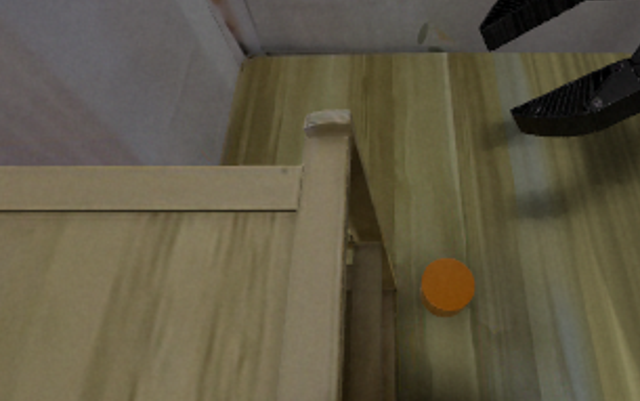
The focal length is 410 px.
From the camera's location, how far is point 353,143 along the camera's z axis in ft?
0.617

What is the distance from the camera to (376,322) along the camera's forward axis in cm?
27.4

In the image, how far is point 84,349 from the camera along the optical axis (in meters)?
0.162

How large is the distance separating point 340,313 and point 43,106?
0.873ft

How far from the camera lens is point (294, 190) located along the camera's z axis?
0.574 feet

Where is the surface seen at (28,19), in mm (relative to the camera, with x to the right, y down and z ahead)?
(-170, -111, 299)

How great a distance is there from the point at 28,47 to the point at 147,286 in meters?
0.216

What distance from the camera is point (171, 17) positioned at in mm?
479

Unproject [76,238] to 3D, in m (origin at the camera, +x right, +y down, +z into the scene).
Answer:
(-0.088, 0.016, 0.184)

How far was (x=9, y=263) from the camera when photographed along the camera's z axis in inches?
7.22

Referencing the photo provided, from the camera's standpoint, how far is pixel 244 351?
0.151m

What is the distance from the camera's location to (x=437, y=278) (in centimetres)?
38.3

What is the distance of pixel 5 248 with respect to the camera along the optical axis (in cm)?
18.7

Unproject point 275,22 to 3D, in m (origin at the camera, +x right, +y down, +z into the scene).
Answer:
(-0.041, -0.247, 0.599)
